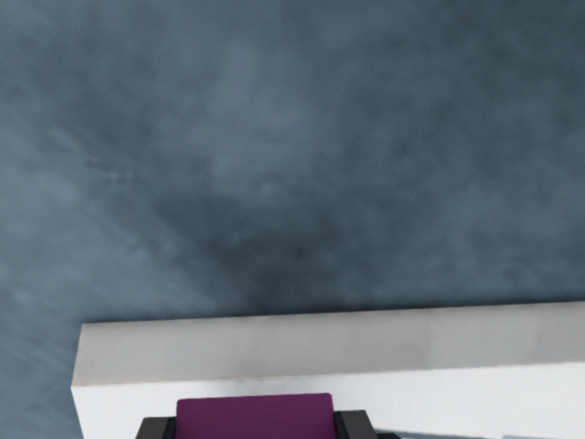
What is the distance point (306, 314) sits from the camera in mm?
206

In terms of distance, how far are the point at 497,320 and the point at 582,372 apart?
0.080 feet

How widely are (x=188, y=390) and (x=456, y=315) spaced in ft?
0.245

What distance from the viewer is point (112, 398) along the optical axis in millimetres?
189

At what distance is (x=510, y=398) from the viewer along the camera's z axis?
0.663 ft

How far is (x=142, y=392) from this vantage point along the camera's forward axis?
0.618ft

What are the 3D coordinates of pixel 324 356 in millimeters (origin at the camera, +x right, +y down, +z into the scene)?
(8, 35, 195)

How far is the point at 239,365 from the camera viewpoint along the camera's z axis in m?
0.192

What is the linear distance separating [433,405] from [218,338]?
0.059 meters

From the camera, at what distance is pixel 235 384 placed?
18.9 cm

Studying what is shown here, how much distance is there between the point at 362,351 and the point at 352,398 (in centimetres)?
1.2

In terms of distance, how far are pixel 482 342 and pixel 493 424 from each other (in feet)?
0.086

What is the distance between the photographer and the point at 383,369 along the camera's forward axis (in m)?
0.192

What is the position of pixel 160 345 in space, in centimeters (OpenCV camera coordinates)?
(-3.4, 3.3, 19.7)

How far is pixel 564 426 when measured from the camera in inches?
8.35

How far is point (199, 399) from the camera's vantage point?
151 mm

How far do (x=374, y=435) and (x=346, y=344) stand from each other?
61mm

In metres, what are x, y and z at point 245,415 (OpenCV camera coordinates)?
(-0.009, 0.038, 0.148)

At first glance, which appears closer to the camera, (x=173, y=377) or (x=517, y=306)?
(x=173, y=377)
